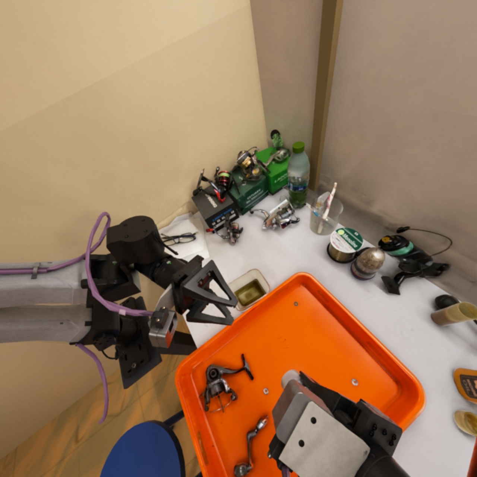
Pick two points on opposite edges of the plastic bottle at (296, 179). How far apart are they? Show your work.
Actual size ≈ 6.0 cm
Edges: (288, 179), (308, 179)
Size in the image = 308 - 288 = 20 px
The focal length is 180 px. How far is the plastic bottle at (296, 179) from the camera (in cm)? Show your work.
Distance = focal length * actual size / size in the image = 180 * 6.0 / 20 = 54.0 cm
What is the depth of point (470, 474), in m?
0.12
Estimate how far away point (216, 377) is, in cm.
40.9
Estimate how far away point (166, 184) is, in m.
0.62
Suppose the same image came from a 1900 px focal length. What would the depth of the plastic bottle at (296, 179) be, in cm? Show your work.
Distance = focal length * actual size / size in the image = 1900 * 6.0 / 20 = 570.0 cm
